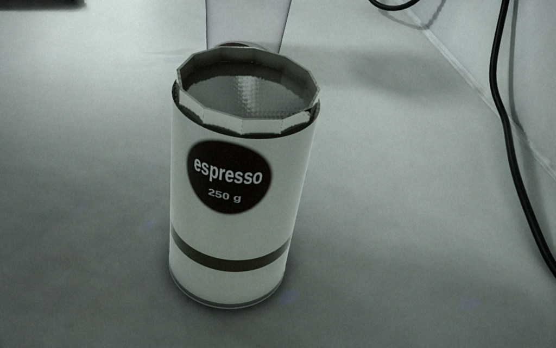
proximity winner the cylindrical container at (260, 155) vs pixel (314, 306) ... cylindrical container at (260, 155)
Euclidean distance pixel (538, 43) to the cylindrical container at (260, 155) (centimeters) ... 36
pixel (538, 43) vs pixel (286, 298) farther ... pixel (538, 43)
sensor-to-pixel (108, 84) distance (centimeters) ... 48
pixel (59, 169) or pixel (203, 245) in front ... pixel (203, 245)
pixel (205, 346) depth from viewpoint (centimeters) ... 29
